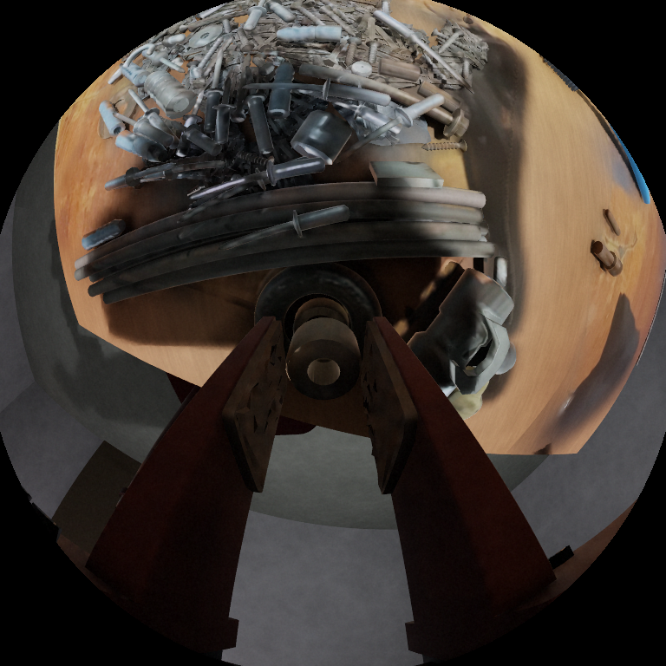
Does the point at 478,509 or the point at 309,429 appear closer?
the point at 478,509

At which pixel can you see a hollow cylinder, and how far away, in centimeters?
(330,345), 6.3 centimeters

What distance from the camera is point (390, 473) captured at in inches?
1.37

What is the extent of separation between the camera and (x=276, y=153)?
6.8 cm

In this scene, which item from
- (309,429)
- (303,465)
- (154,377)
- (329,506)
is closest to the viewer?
(309,429)

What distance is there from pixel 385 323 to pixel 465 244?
48 millimetres

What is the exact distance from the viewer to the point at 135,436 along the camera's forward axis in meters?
1.160

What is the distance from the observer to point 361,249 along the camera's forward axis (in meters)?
0.075

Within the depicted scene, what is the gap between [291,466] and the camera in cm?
119.0

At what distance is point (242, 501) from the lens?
3.2 centimetres

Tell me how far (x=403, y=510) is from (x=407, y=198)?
8.5 cm

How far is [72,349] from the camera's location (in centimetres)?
88.6

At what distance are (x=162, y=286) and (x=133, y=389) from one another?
4.697 feet

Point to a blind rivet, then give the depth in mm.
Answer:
(339, 212), 66 mm

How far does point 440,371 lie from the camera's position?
0.258 feet

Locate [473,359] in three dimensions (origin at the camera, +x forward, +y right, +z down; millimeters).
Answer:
(89, 59, 11)

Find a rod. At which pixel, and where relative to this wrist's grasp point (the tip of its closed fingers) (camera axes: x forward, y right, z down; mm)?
[453, 231], offset (2, 45, -42)

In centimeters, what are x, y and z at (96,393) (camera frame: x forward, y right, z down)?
(102.0, -160.6, 41.0)

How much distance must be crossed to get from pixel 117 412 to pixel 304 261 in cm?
182.9

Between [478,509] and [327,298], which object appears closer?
[478,509]
